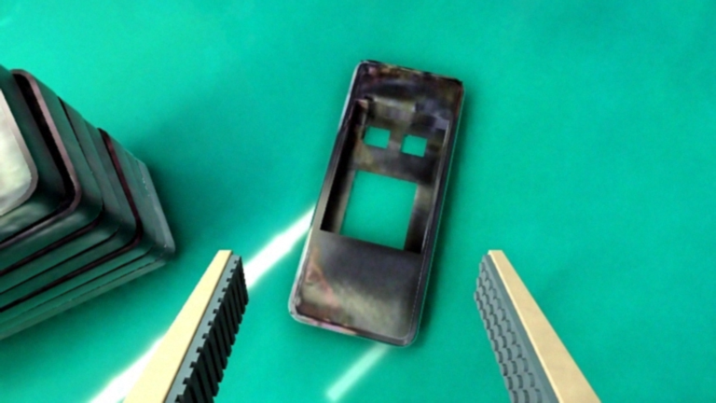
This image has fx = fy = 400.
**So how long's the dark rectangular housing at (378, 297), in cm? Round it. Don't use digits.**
thirteen centimetres

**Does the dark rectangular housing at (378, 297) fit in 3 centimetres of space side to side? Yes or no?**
no

